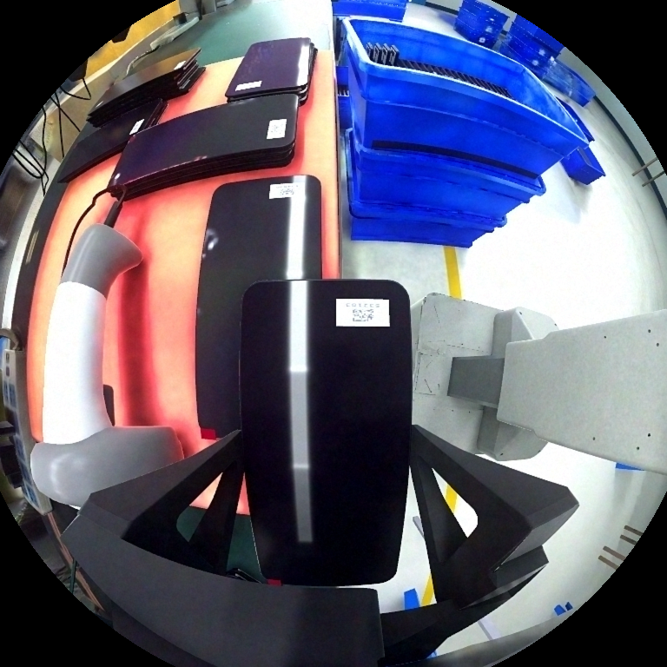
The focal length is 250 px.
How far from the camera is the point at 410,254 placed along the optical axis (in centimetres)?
101.1

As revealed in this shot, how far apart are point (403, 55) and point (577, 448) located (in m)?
1.017

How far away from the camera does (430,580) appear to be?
83.6 centimetres

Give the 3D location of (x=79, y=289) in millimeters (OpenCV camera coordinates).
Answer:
(-132, -23, 83)

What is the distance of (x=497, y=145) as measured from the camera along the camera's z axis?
1.355 ft

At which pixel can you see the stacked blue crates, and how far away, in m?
[423,196], 0.690 m

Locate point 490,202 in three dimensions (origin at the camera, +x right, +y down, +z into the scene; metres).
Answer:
(0.525, -0.438, 0.661)

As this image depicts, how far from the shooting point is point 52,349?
0.067 meters

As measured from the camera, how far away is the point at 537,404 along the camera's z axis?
1.058 ft

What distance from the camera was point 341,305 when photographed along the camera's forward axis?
10.9cm

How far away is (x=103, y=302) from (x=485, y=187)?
862 mm

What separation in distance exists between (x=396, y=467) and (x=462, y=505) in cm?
123.3

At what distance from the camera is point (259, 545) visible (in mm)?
95

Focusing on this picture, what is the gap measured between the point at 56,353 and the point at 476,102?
0.666 metres

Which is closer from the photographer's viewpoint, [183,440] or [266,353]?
[266,353]

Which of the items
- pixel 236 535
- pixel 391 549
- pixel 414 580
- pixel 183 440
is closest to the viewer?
pixel 391 549

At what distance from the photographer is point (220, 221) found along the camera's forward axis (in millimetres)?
142

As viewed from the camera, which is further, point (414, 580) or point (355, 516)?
point (414, 580)

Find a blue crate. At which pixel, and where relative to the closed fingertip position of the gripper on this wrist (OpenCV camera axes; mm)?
[533,141], offset (486, -510, 240)

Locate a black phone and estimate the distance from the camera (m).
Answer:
(244, 124), 0.134 m
